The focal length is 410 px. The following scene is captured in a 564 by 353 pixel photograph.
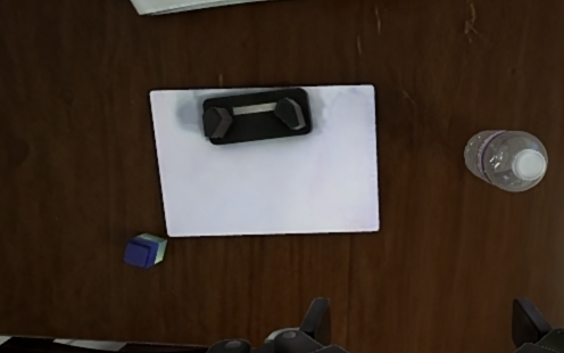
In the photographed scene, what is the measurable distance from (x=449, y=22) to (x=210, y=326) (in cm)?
55.0

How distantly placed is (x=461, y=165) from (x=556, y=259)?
0.644 feet

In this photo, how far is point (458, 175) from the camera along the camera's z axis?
1.742 feet

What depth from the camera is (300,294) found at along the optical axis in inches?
24.14

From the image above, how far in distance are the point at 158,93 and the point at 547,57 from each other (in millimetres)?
520

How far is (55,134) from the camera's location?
0.683m

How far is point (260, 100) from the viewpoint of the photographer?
0.575m

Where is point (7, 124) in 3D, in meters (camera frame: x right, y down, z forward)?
(-0.347, -0.065, 0.700)

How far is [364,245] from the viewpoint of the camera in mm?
579

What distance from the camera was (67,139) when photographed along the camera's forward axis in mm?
679

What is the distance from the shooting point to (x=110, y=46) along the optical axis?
64.6cm

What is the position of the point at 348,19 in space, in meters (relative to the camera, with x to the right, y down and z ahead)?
(0.096, -0.204, 0.553)

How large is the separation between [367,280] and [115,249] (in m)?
0.366

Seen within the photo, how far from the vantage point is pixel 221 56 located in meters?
0.606
